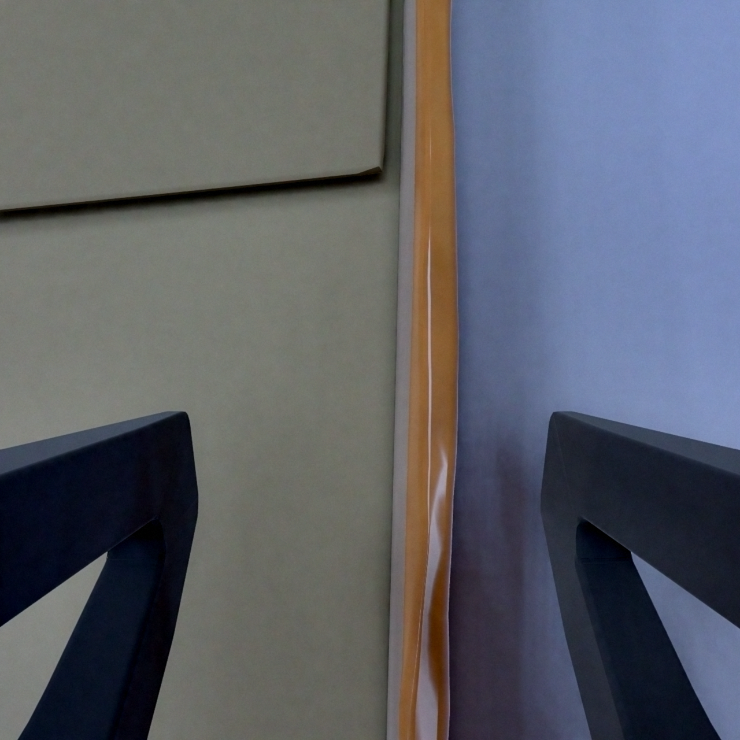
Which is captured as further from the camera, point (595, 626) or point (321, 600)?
point (321, 600)

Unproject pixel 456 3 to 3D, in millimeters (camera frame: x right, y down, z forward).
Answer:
(18, -78, 150)

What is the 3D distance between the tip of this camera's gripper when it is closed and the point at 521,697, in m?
0.06

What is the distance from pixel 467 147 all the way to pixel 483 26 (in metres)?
0.03

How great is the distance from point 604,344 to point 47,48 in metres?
0.13

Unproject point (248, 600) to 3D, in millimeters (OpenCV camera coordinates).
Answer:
(-22, 42, 129)

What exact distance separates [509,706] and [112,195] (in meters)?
0.12

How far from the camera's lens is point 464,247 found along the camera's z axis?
0.454ft

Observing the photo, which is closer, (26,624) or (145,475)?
(145,475)

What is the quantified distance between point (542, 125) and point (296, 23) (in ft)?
0.18

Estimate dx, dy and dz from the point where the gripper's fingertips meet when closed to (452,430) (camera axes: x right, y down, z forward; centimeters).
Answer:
(1.2, -0.3, 1.0)

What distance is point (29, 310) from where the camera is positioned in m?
0.15

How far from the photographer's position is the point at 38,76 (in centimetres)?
15.4

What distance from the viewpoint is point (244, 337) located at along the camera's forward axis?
0.14 m

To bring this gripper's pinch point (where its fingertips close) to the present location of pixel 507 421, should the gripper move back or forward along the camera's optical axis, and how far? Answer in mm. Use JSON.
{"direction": "forward", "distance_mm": 41}

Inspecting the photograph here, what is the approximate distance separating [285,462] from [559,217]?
0.07m

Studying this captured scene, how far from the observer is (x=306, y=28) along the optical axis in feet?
0.47

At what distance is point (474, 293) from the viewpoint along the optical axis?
0.14m

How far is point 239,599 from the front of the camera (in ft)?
0.42

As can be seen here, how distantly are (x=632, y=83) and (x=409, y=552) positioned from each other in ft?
0.33

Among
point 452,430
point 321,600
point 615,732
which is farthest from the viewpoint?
point 321,600

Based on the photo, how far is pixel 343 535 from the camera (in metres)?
0.13

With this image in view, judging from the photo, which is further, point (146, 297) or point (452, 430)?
point (146, 297)

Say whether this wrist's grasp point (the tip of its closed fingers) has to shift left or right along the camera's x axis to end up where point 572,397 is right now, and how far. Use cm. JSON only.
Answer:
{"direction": "right", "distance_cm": 3.7}

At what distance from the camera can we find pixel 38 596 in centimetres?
4.9

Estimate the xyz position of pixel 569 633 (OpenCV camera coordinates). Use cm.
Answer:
(2.2, 2.9, 7.7)

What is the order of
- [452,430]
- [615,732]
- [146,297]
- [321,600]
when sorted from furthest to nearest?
[146,297]
[321,600]
[452,430]
[615,732]
